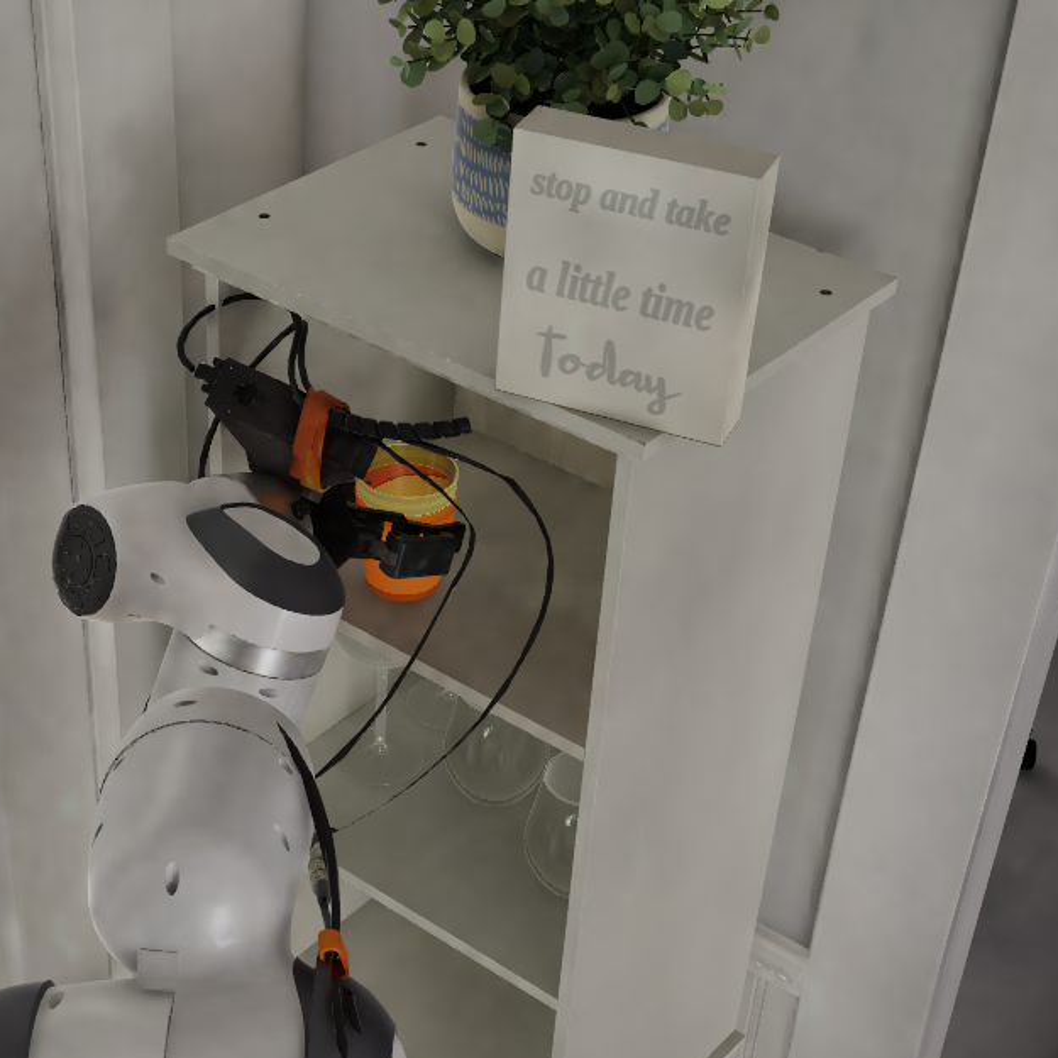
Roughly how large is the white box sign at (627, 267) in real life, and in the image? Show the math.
True span ≈ 17.7 cm
Edges: (604, 417), (649, 128)
Span in the image = √((649 − 604)² + (417 − 128)²) = 292 px
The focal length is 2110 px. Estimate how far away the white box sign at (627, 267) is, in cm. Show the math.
Depth = focal length × true span ÷ span in the image = 2110 × 17.7 ÷ 292 = 127.9 cm
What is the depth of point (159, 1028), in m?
0.953
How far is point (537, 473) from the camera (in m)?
1.734
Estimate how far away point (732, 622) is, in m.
1.518
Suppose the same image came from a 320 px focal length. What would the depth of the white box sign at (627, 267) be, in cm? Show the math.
Depth = focal length × true span ÷ span in the image = 320 × 17.7 ÷ 292 = 19.4 cm
